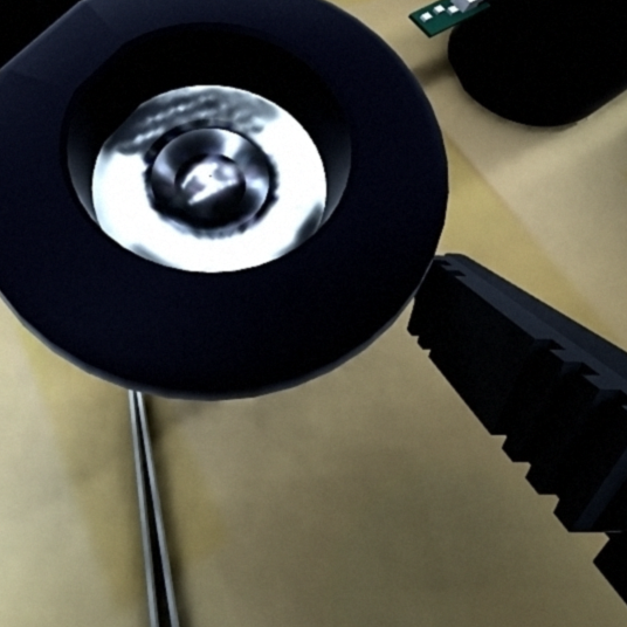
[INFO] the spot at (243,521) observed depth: 0.148 m
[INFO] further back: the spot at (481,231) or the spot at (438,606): The spot at (481,231)
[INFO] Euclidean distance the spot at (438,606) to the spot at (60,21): 0.211 m
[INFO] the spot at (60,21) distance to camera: 0.051 m
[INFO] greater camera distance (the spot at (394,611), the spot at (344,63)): The spot at (394,611)
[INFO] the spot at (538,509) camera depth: 0.184 m
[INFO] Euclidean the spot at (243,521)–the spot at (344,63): 0.152 m
